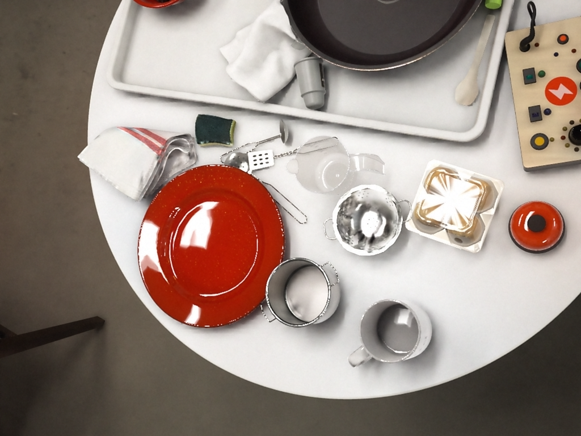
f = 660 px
1. camera-to-red plate located at <221, 280> minus camera-to-point at <561, 59>?
6.2 in
2. Work out how far the white mug located at <405, 335> is from the red striped towel located at <121, 167>.
21.0 in
3. The gray cylinder located at <312, 90> — depth?
38.8 in
